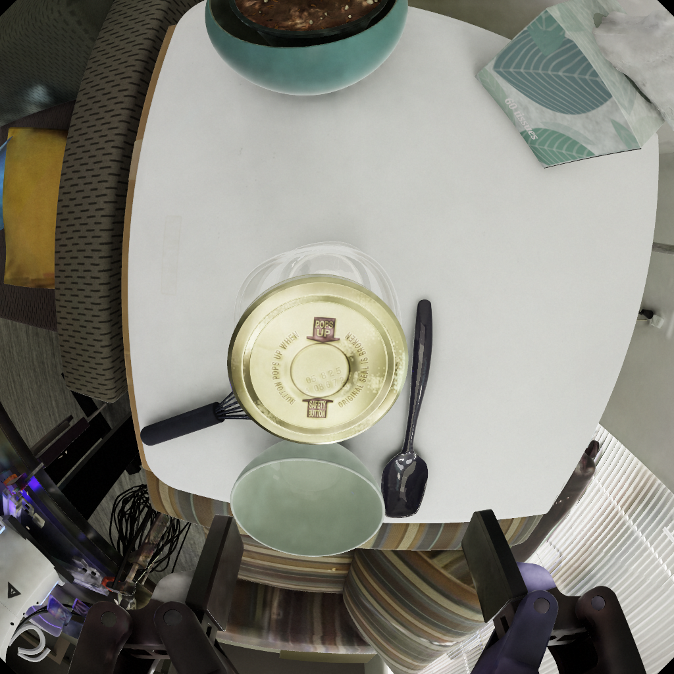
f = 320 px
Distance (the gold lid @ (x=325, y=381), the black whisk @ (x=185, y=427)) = 0.25 m
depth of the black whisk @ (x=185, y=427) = 0.29 m
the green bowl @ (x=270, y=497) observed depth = 0.33 m
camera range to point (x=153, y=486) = 0.43 m
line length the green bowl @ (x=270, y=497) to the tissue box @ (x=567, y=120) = 0.47 m
